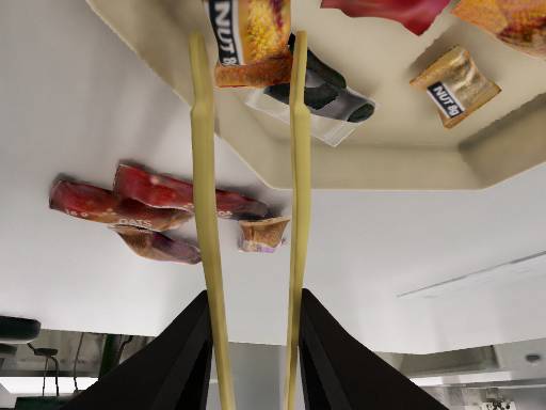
> The surface at (503, 99) closer than the gold wrapped candy located at (446, 80)? Answer yes or no.
No
> Report the depth value at the surface at (166, 193).
22.9cm
> Can you tell me which is farther away, the surface at (462, 19) or the surface at (194, 168)?
The surface at (462, 19)
> I need to know if the surface at (204, 195) is closer than 20cm to the camera. Answer yes or no.
Yes
